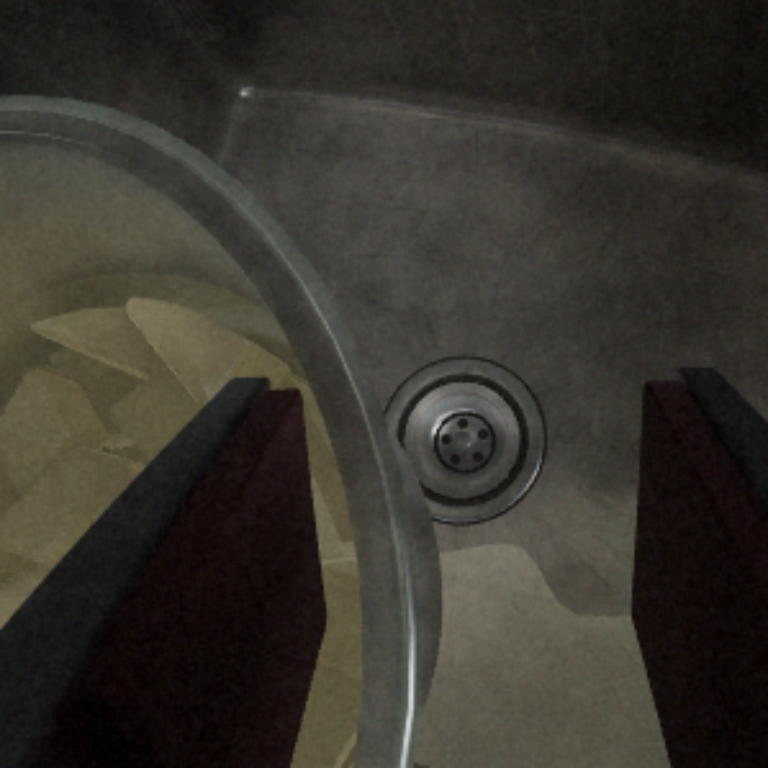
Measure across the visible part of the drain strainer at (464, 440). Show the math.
Real size ≈ 8.3 cm
Endpoints: (403, 440), (520, 440)
Size in the image = 520 − 403 = 117 px
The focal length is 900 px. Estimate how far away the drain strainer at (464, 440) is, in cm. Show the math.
Distance = focal length × real size / size in the image = 900 × 8.3 / 117 = 63.8 cm
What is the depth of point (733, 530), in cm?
4.9
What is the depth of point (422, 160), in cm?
63.4
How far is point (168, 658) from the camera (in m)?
0.040
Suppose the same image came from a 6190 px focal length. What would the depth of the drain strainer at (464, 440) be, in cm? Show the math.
Distance = focal length × real size / size in the image = 6190 × 8.3 / 117 = 439.1 cm
